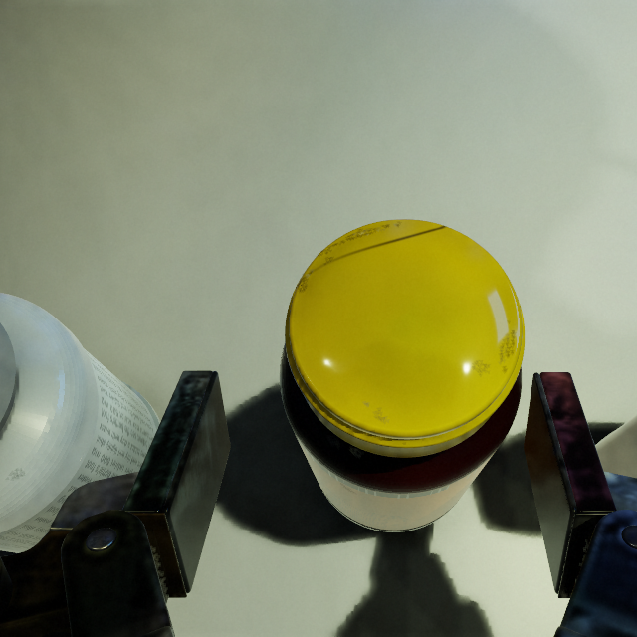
> In this wrist-cam shot, is the surface at <504, 497> on the left or the right side of the fingers?
right
> The gripper tips — how far from the surface at <382, 182>?
roughly 12.0 centimeters
> What's the remaining forward stroke to the surface at <530, 311>?
roughly 8.0 centimeters
> Question for the scene: gripper goes 6.5 centimeters ahead in its facing direction — is the surface at <504, 497> still beyond it? Reply YES or NO.
NO
> left or right of the gripper, the surface at <530, 311>?
right
